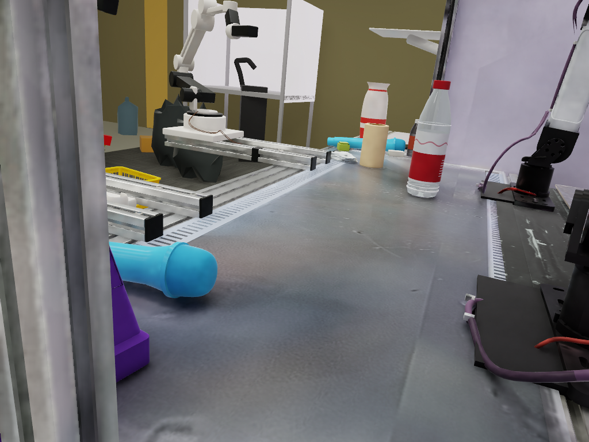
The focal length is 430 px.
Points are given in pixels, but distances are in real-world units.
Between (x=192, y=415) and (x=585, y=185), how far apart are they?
4.038ft

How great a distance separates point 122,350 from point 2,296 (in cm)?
15.1

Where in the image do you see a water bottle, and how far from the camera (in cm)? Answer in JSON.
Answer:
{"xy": [433, 159], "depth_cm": 80.2}

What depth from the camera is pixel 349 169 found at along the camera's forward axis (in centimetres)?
103.9

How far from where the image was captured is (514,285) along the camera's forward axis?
1.555ft

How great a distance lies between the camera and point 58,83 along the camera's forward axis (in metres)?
0.13

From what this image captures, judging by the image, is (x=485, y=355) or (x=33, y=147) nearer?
(x=33, y=147)

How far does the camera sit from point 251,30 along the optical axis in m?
0.94

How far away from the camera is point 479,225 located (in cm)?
69.2

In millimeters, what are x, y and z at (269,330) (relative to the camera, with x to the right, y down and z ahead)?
(-21, 90, 358)

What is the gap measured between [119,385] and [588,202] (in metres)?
0.39

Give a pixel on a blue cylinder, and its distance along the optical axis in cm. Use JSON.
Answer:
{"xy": [192, 273], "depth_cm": 36.6}

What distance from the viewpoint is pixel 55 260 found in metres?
0.14

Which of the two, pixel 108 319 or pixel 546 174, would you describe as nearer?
pixel 108 319

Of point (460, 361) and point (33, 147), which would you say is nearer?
point (33, 147)

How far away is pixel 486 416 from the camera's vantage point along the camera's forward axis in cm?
28.4

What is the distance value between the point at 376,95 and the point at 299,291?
1.13 m

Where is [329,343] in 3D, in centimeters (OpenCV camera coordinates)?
(2.8, 9.8, 34.7)

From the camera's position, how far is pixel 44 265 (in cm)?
13.2
